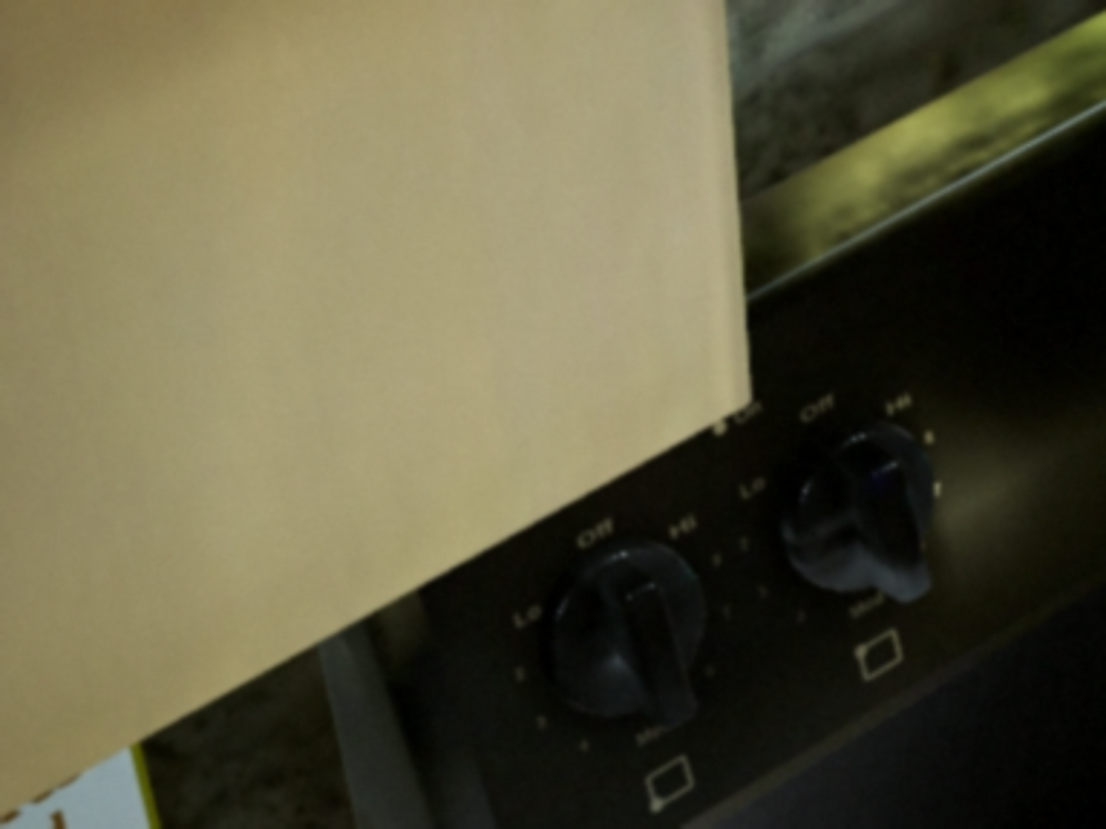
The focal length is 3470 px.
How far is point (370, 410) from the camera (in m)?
0.475
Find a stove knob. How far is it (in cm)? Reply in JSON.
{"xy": [859, 531], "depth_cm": 92.3}
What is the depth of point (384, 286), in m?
0.462
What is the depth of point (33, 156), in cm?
41.3
